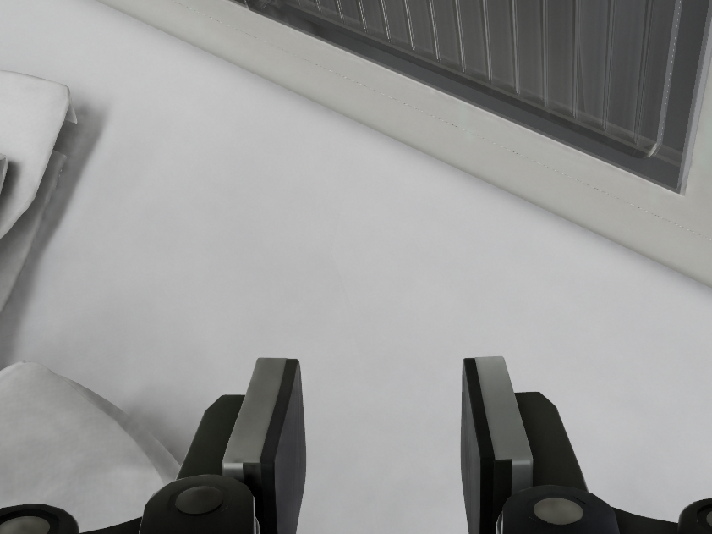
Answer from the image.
jaw tip to pixel (149, 357) distance (inches): 8.9
